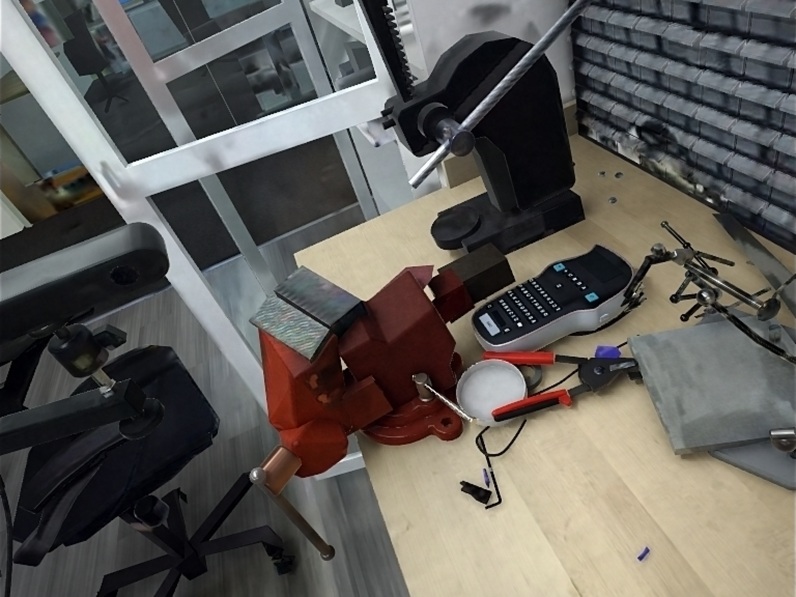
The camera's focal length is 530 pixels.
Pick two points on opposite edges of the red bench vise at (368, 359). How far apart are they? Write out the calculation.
Actual span ≈ 26.5 cm
Opposite edges: (289, 275), (444, 440)
Span in pixels = √((444 − 289)² + (440 − 275)²) = 226 px
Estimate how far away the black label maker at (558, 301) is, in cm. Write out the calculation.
Actual span ≈ 20.8 cm
Opposite edges: (476, 338), (634, 269)
Span in pixels = √((634 − 476)² + (338 − 269)²) = 172 px
Distance = focal length × actual span / span in pixels = 530 × 20.8 / 172 = 64.1 cm
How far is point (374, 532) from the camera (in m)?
1.546
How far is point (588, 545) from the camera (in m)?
0.478
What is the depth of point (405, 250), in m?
0.907
